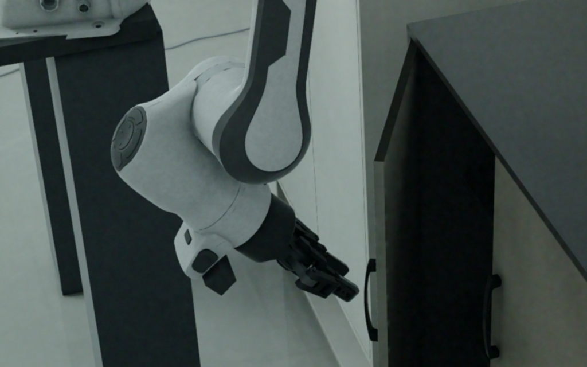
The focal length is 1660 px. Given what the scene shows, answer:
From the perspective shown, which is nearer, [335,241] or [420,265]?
[420,265]

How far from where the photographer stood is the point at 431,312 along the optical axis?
2.362 metres

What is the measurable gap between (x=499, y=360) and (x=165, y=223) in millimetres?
520

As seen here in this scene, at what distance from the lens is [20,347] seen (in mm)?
3000

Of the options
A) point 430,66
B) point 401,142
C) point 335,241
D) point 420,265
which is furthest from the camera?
point 335,241

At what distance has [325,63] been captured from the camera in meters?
2.544

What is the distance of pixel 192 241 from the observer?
5.979ft

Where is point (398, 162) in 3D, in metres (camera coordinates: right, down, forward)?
(0.125, -0.025, 1.986)

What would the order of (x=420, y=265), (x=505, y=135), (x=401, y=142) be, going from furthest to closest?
(x=420, y=265) → (x=401, y=142) → (x=505, y=135)

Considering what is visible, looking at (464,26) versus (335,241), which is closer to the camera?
(464,26)

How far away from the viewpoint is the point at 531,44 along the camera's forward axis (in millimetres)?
2042

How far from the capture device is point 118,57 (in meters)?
2.110

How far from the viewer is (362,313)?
2.653m

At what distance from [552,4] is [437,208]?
0.327m

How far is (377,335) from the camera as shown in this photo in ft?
6.691

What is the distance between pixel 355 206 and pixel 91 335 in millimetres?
444

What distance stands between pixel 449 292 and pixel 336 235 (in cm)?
40.1

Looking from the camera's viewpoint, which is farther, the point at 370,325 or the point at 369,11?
the point at 369,11

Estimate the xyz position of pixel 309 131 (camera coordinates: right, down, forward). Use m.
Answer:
(0.017, -0.053, 1.704)

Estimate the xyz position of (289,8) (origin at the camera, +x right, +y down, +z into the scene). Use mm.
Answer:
(-4, -174, 1652)

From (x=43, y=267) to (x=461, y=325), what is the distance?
108.0 centimetres

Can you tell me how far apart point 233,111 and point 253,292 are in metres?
1.454

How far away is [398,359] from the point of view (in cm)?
213.1
